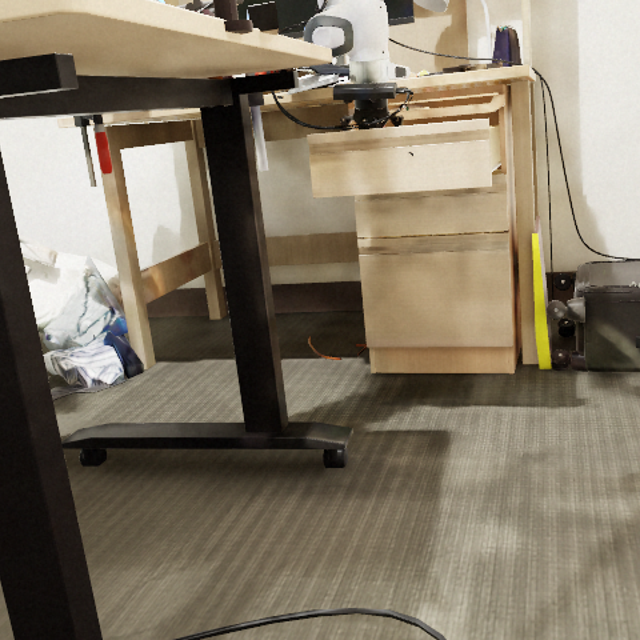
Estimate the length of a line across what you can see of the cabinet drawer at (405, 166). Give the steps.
Real size ≈ 13.5 cm
Opposite edges: (402, 126), (408, 191)
Apparent size = √((408 - 402)² + (191 - 126)²) = 65 px
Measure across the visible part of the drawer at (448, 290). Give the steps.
Real size ≈ 38.5 cm
Opposite edges: (362, 294), (510, 288)
Apparent size = √((510 - 362)² + (294 - 288)²) = 148 px
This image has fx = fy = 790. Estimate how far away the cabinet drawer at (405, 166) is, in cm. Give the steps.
Distance = focal length · real size / apparent size = 790 · 13.5 / 65 = 164.1 cm
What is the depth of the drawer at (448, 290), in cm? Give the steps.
Distance = focal length · real size / apparent size = 790 · 38.5 / 148 = 205.5 cm
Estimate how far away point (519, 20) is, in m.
2.49
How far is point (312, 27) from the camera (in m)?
1.64
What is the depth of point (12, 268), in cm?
78.0
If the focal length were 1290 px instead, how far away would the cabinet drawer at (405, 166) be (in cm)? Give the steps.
Distance = focal length · real size / apparent size = 1290 · 13.5 / 65 = 267.9 cm
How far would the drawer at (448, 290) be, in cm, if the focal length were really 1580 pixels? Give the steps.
Distance = focal length · real size / apparent size = 1580 · 38.5 / 148 = 411.0 cm
